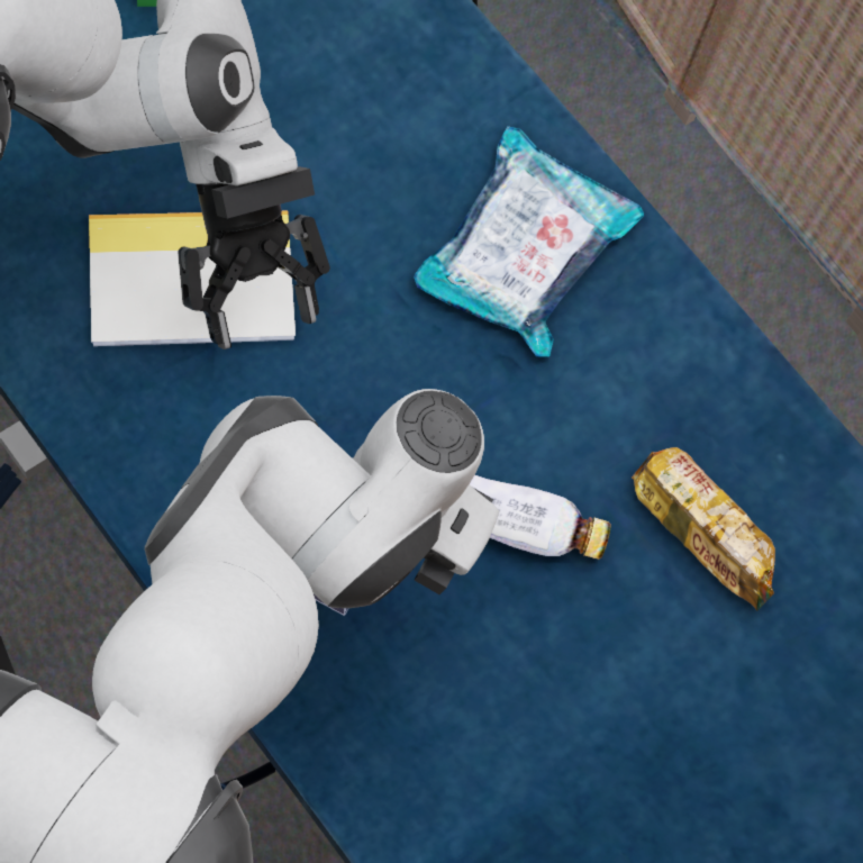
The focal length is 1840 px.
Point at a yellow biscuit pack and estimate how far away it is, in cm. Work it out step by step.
Location: (674, 508)
Endpoints: (646, 459), (772, 589)
Span in pixels = sqrt((772 - 646)**2 + (589 - 459)**2) = 181 px
Actual span ~ 18.2 cm
Depth = focal length * actual span / span in pixels = 1840 * 18.2 / 181 = 185.0 cm
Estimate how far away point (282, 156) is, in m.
1.684
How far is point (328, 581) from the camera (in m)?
1.379
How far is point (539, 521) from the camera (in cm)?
182.9
